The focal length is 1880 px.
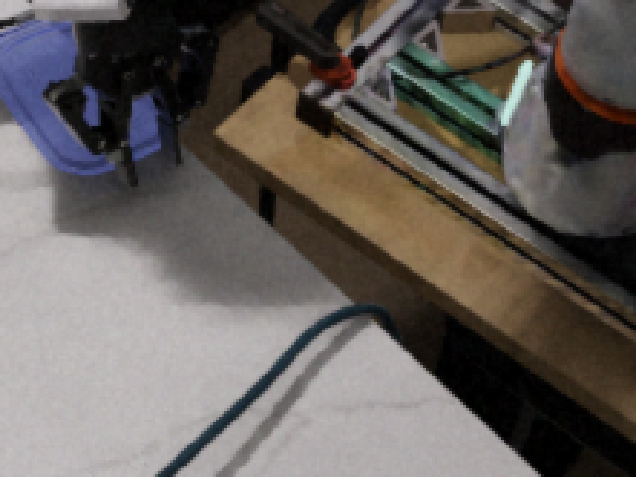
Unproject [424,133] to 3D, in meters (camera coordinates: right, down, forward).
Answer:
(0.093, -0.093, 1.673)

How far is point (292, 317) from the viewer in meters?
1.357

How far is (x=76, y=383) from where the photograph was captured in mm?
1303

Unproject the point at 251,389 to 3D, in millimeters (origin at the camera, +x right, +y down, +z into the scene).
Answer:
(-45, 102, 1269)

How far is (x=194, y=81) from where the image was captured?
1397mm

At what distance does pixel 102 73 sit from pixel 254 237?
0.562ft

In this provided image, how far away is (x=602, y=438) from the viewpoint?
1.636 meters

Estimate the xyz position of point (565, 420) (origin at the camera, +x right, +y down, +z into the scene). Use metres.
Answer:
(0.213, 0.158, 1.656)

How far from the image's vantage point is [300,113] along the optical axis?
67.08 inches

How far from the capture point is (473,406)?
1754 millimetres

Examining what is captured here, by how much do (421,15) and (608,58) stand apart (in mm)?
332

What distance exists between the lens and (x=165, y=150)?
141.5 cm

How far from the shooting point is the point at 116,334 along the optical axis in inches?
52.38

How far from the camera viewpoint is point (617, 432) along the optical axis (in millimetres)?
1617
